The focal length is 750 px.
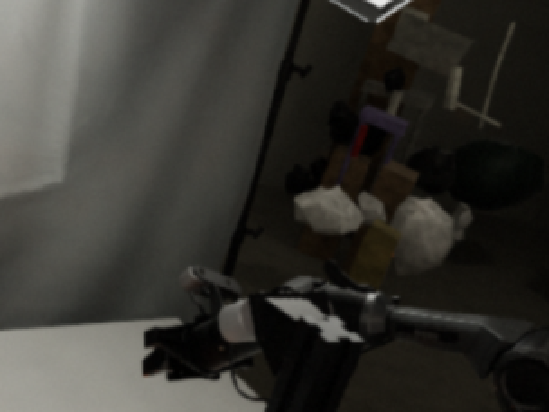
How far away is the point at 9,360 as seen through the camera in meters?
1.19

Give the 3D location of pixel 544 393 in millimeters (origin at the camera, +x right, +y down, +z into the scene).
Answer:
(229, 160, 642)

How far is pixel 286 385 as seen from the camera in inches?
18.01

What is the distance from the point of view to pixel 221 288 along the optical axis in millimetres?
895

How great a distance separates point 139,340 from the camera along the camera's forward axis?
1390mm

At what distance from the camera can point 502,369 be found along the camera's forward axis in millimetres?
657

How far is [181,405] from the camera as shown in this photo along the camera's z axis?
123.1cm

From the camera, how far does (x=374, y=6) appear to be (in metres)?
1.09

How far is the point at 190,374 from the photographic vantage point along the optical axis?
2.992ft

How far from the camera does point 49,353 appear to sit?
1.25 m
